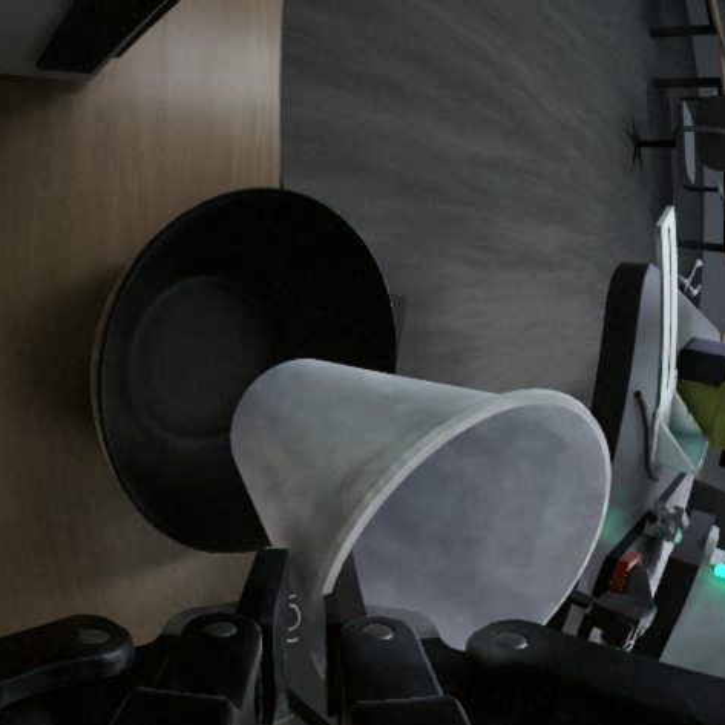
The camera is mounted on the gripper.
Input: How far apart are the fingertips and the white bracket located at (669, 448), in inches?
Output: 11.7 in
